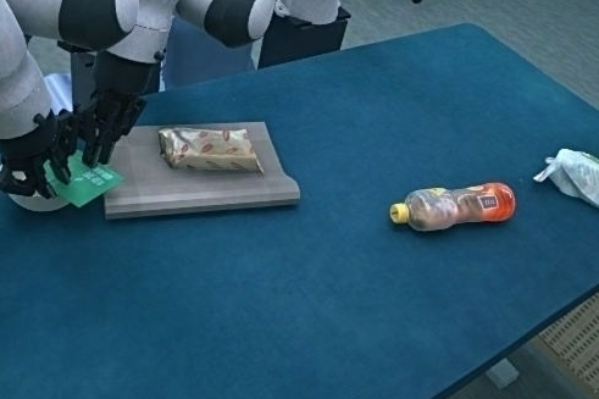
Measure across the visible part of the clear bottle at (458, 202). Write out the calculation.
Physical span ≈ 5.5 cm
Opposite edges: (457, 189), (461, 223)
Span in the image = sqrt((461 - 457)^2 + (223 - 189)^2) = 34 px
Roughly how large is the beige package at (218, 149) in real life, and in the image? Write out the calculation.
Physical span ≈ 15.6 cm
Opposite edges: (160, 147), (253, 151)
Span in the image = sqrt((253 - 160)^2 + (151 - 147)^2) = 93 px
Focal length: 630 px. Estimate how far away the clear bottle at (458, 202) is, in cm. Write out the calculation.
Depth = focal length * physical span / span in the image = 630 * 5.5 / 34 = 101.9 cm
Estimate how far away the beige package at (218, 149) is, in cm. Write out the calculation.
Depth = focal length * physical span / span in the image = 630 * 15.6 / 93 = 105.7 cm
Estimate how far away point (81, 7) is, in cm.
60.4
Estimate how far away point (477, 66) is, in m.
1.47
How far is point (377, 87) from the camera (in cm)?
132.8
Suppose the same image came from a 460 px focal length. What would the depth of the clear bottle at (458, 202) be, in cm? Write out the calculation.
Depth = focal length * physical span / span in the image = 460 * 5.5 / 34 = 74.4 cm
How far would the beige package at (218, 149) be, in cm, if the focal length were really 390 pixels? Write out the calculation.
Depth = focal length * physical span / span in the image = 390 * 15.6 / 93 = 65.4 cm
